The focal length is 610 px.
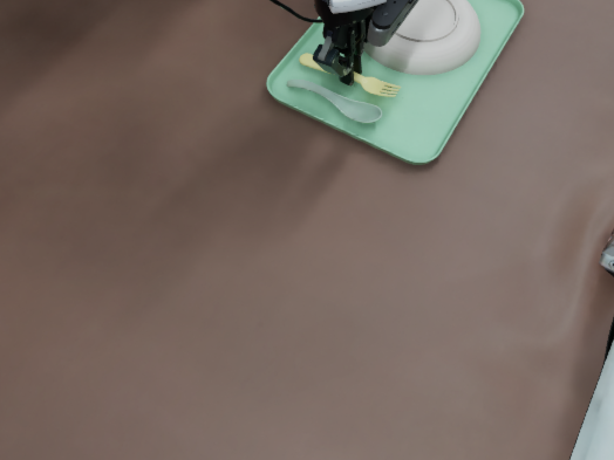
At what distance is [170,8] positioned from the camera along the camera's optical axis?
0.972 m

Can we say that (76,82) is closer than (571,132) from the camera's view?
No

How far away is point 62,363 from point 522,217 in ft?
1.899

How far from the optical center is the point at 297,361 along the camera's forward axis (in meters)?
0.688

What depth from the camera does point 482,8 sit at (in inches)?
37.97

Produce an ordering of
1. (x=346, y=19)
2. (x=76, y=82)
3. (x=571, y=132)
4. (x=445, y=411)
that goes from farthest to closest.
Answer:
(x=76, y=82) > (x=571, y=132) > (x=346, y=19) > (x=445, y=411)

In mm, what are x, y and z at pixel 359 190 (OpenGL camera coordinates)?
(71, 52, -802)

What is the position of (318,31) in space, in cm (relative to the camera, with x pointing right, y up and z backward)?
(2.0, 30.1, -94.0)

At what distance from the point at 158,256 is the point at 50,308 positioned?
5.16 inches

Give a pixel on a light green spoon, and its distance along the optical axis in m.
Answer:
[341,103], 0.858 m

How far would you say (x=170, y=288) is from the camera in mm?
737

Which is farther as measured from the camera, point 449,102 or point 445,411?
point 449,102

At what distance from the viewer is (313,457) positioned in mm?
636

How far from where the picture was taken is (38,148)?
0.843 m

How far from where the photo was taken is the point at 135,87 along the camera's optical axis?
2.932ft

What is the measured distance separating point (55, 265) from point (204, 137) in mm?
249

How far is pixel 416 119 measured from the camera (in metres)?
0.853

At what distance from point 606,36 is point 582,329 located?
51.3cm
